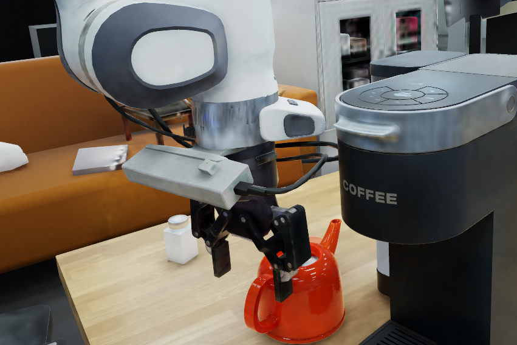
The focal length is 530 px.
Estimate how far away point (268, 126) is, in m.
0.51
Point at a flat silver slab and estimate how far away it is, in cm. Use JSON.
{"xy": [87, 157], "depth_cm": 223.3}
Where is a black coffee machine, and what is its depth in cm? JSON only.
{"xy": [466, 173], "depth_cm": 43.3}
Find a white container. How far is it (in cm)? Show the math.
Location: (186, 244)
Edge pixels: (177, 214), (184, 264)
Span in pixels = √((184 - 177)² + (264 - 214)²) = 50 px
True span ≈ 7.4 cm
Depth = focal length × true span / span in pixels = 530 × 7.4 / 50 = 78.4 cm
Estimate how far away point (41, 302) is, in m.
2.03
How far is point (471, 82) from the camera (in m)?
0.49
